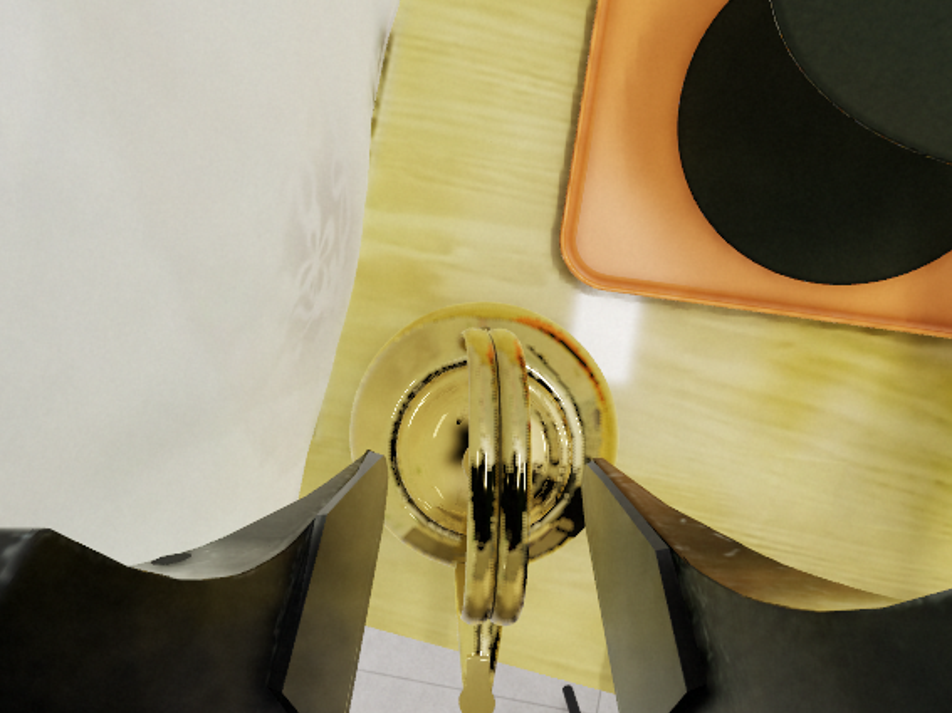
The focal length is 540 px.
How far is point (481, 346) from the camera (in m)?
0.174
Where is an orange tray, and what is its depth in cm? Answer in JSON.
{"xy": [642, 222], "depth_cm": 30.3}
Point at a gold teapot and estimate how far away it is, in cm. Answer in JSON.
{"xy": [469, 341], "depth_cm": 18.1}
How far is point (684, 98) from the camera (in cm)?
29.5
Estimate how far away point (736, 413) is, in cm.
30.6
